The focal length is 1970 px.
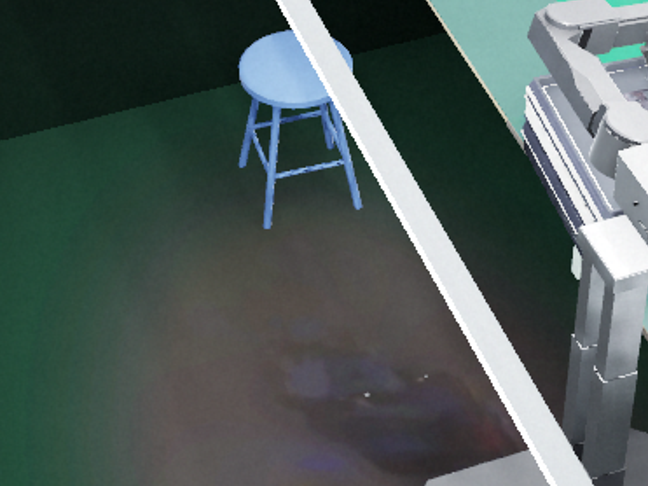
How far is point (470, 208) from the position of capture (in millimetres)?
5570

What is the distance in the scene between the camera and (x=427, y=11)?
20.387 feet

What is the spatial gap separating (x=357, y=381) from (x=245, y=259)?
543 mm

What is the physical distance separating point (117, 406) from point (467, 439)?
2.944 feet

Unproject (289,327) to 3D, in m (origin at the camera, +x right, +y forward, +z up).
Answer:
(-0.093, 5.254, -0.226)

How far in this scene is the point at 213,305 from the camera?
17.442 feet

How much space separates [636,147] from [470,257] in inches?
65.59

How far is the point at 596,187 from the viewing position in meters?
4.23

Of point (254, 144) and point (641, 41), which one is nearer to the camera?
point (641, 41)

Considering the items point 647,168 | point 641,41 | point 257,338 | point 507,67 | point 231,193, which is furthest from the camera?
point 231,193

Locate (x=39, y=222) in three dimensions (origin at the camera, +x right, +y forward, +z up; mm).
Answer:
(-807, 5553, 57)

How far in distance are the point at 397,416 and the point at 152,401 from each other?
63.0 centimetres

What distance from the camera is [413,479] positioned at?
488.5 centimetres

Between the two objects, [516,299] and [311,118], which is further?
[311,118]

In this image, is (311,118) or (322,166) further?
(311,118)

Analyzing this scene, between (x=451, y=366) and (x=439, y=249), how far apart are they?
2616 millimetres

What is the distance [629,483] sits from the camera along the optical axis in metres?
4.57

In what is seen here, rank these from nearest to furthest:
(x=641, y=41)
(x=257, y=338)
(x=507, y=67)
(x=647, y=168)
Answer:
(x=647, y=168) → (x=641, y=41) → (x=507, y=67) → (x=257, y=338)

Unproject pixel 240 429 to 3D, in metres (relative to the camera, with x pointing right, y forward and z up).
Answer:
(-0.213, 5.006, -0.473)

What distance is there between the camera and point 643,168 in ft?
12.30

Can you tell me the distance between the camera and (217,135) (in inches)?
228.68

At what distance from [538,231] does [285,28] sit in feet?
3.83

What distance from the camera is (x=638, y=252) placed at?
3755 mm
